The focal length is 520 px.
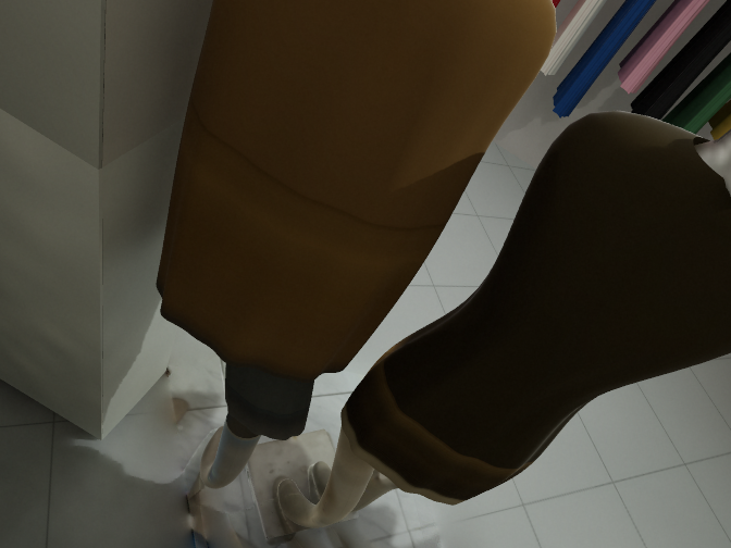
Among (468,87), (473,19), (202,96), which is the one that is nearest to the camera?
(473,19)

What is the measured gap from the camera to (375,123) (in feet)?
1.642

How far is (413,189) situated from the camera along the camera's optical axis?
21.85 inches

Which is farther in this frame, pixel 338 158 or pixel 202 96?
pixel 202 96

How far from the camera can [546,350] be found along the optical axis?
59.6cm

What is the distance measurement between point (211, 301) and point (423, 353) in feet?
1.037

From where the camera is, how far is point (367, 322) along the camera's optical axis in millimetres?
760

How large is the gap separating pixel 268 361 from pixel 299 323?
0.417 feet

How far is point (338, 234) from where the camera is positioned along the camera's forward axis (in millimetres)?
597

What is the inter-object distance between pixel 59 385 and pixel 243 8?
43.13 inches

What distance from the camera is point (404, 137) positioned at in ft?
1.663

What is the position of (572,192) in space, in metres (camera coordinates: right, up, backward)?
(0.199, 0.078, -0.496)

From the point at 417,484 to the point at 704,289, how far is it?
0.580 metres

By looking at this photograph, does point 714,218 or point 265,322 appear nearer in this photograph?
point 714,218

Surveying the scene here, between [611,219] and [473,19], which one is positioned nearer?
[473,19]

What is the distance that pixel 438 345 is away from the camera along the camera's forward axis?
0.733 metres

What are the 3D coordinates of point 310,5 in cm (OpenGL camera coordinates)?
(-4.8, 23.5, -46.0)

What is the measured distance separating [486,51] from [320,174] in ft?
0.649

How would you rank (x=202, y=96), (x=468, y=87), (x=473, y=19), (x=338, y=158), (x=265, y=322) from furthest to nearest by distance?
(x=265, y=322), (x=202, y=96), (x=338, y=158), (x=468, y=87), (x=473, y=19)

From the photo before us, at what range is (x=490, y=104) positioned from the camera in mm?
504

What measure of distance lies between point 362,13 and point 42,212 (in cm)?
54.8

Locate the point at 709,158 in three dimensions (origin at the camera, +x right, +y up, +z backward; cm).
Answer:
(31.7, 10.7, -47.4)

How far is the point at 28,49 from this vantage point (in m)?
0.542
